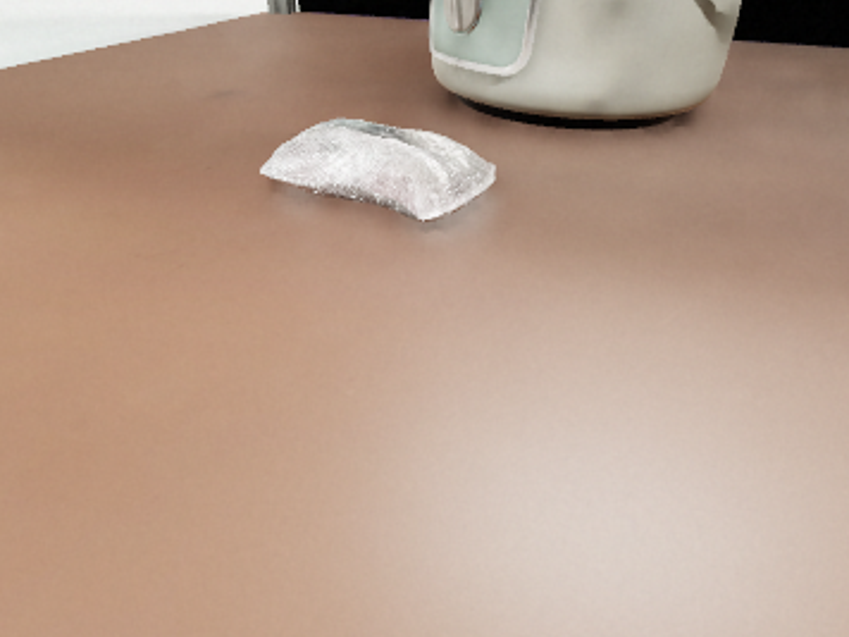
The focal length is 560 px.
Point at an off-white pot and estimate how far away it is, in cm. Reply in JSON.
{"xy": [595, 48], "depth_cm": 39.6}
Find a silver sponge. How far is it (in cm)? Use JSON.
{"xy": [323, 151], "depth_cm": 31.0}
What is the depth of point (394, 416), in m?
0.179
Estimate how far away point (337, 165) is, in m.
0.309
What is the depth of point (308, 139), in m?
0.316
